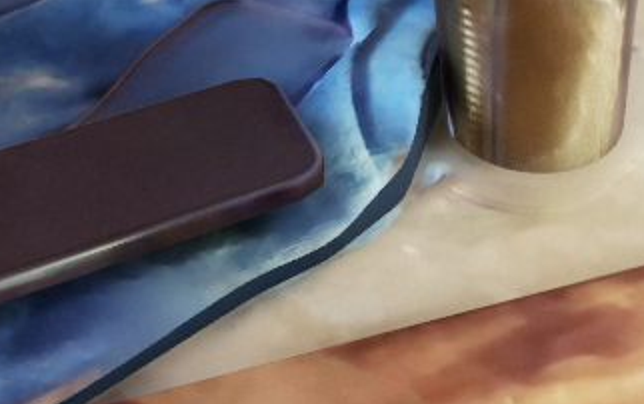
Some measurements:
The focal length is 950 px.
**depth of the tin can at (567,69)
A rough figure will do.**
Approximately 0.35 metres.

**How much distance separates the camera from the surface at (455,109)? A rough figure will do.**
The surface at (455,109) sits about 0.39 metres away.

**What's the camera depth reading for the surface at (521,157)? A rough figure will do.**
It's about 0.38 metres away.

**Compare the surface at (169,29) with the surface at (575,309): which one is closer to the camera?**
the surface at (575,309)

